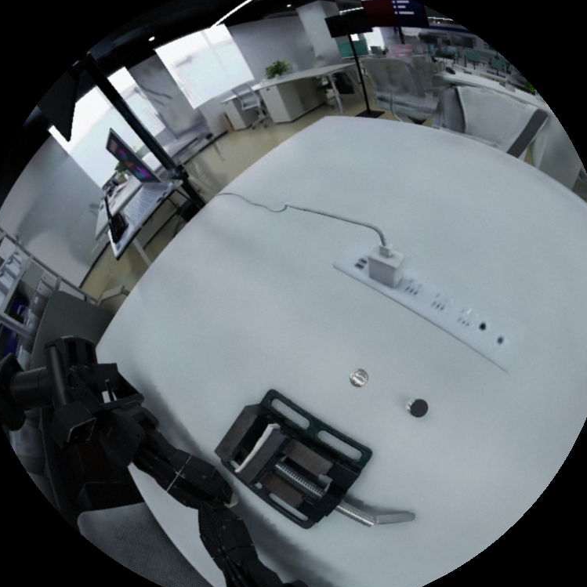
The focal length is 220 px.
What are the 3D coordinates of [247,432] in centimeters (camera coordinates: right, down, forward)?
(-5.2, 15.5, 20.8)

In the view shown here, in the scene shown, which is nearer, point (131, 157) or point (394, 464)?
point (394, 464)

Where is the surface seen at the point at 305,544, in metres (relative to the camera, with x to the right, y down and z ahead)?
(0.015, 0.312, 0.143)

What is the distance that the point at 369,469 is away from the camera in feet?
0.594

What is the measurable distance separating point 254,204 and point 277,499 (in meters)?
0.547

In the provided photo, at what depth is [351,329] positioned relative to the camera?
27.1 centimetres

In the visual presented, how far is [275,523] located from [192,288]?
1.399ft

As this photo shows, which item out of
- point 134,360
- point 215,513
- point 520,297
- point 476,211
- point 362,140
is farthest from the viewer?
point 362,140

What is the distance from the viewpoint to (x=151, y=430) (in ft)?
0.661

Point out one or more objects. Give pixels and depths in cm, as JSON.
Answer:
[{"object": "white power adapter", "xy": [382, 268], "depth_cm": 25.3}, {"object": "white charger cable", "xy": [385, 248], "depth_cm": 22.9}, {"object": "bench vise", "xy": [259, 440], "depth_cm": 19.3}, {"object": "tablet", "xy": [115, 221], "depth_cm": 53.2}]

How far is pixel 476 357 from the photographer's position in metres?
0.195

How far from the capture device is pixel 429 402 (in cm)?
19.5

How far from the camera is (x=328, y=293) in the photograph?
306 mm

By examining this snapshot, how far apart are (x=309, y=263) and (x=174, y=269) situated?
33.4 cm

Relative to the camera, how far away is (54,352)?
0.615ft

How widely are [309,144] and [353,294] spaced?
52.8cm

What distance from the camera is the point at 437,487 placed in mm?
139

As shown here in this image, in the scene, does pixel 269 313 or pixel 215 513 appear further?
pixel 269 313
